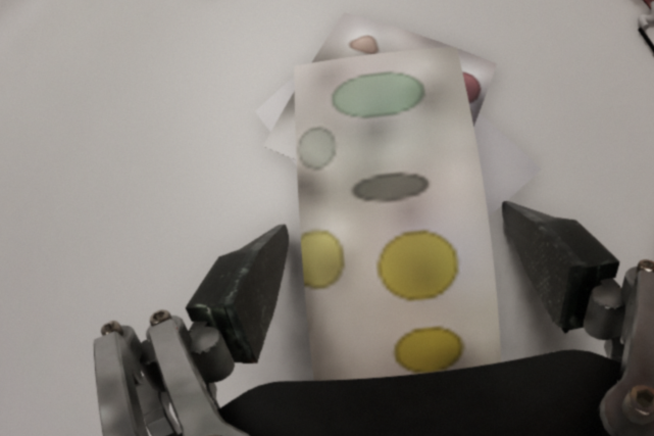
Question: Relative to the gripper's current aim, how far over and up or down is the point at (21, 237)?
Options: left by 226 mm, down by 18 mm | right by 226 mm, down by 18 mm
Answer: left by 226 mm, down by 18 mm

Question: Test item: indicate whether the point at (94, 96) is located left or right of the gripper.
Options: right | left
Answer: left

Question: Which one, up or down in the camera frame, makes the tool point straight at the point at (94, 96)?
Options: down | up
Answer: up

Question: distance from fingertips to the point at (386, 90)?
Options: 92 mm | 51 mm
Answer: 51 mm

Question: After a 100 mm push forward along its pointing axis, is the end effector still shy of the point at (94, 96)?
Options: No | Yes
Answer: No

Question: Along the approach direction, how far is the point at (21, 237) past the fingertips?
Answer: 5 mm

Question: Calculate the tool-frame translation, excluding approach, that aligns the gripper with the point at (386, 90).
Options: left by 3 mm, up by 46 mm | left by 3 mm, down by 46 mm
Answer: left by 3 mm, up by 46 mm

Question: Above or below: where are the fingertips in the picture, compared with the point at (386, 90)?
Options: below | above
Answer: below

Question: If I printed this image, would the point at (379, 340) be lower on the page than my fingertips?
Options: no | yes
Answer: yes

